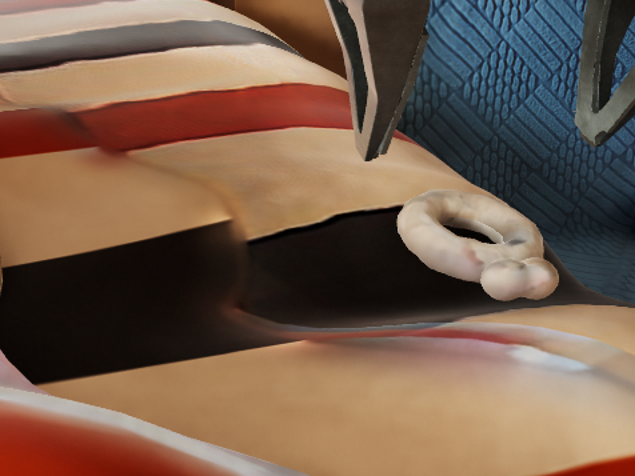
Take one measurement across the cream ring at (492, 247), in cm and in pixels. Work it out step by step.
Physical size ≈ 6.9 cm
Endpoints: (404, 206), (558, 278)
Apparent size = √((558 − 404)² + (278 − 206)²) = 170 px
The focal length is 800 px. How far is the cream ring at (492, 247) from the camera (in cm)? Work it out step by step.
Distance = focal length × physical size / apparent size = 800 × 6.9 / 170 = 32.5 cm
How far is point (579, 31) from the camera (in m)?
0.706
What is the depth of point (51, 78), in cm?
58.2
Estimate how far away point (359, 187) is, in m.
0.385
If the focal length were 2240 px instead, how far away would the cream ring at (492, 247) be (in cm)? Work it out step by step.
Distance = focal length × physical size / apparent size = 2240 × 6.9 / 170 = 90.9 cm
